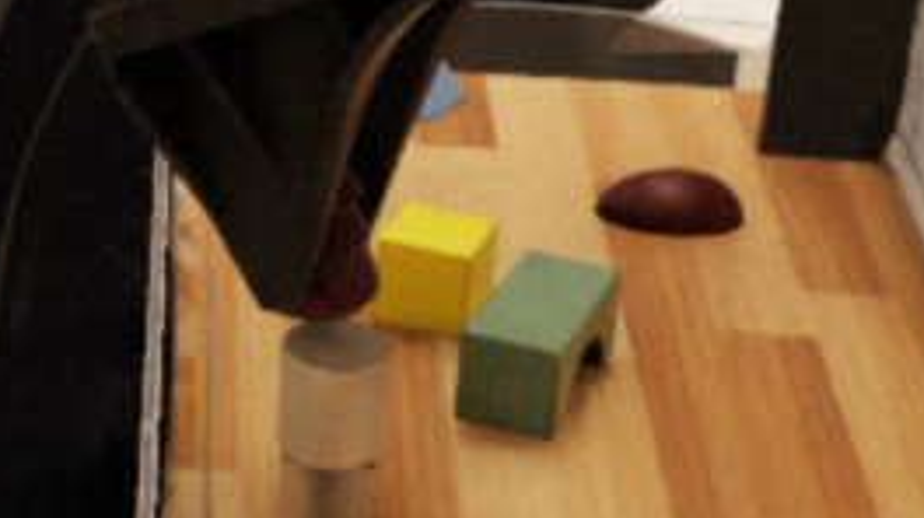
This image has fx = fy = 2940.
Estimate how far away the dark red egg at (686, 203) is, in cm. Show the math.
Physical size ≈ 4.8 cm
Opposite edges: (595, 203), (742, 203)
Size in pixels = 742 − 595 = 147 px
Distance from the camera = focal length × physical size / size in pixels = 2940 × 4.8 / 147 = 96.0 cm
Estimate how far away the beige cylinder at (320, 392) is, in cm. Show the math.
Physical size ≈ 2.7 cm
Opposite edges: (280, 390), (388, 397)
Size in pixels = √((388 − 280)² + (397 − 390)²) = 108 px
Distance from the camera = focal length × physical size / size in pixels = 2940 × 2.7 / 108 = 73.5 cm
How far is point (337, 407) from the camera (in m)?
0.750
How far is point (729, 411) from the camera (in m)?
0.869
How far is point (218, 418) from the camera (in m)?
0.834
